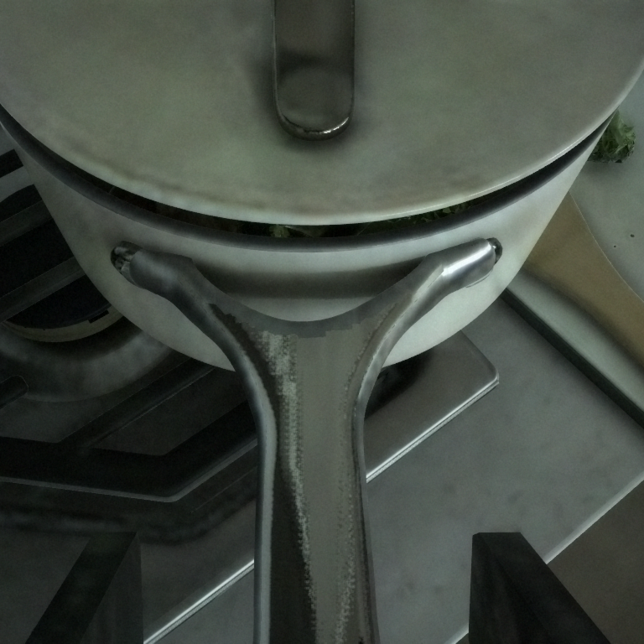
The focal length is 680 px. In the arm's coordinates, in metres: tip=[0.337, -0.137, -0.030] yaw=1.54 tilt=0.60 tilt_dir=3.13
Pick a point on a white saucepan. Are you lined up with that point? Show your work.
White saucepan: pixel (372, 303)
Where the gripper would land, going straight down: (303, 599)
Error right in the image: about 0.017 m
Error up in the image: about 0.067 m
Image right, in the arm's axes = (cos(yaw), sin(yaw)) = (cos(1.54), sin(1.54)) = (0.031, 1.000)
Image up, in the arm's axes = (-sin(yaw), cos(yaw)) = (-1.000, 0.031)
Move = error right * image right + error up * image up = 0.017 * (0.031, 1.000) + 0.067 * (-1.000, 0.031) = (-0.066, 0.019) m
Goal = tip + move = (0.337, -0.137) + (-0.066, 0.019) = (0.271, -0.118) m
Distance to move = sqrt((-0.066)^2 + 0.019^2) = 0.069 m
Lined up (within 0.02 m)? 0.069 >= 0.02, so no
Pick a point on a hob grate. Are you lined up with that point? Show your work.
Hob grate: pixel (137, 475)
Where the gripper would land, going straight down: (303, 599)
Error right in the image: about -0.060 m
Error up in the image: about 0.051 m
Image right, in the arm's axes = (cos(yaw), sin(yaw)) = (cos(1.54), sin(1.54)) = (0.031, 1.000)
Image up, in the arm's axes = (-sin(yaw), cos(yaw)) = (-1.000, 0.031)
Move = error right * image right + error up * image up = -0.060 * (0.031, 1.000) + 0.051 * (-1.000, 0.031) = (-0.053, -0.058) m
Goal = tip + move = (0.337, -0.137) + (-0.053, -0.058) = (0.284, -0.195) m
Distance to move = sqrt((-0.053)^2 + (-0.058)^2) = 0.079 m
Lined up (within 0.02 m)? 0.079 >= 0.02, so no
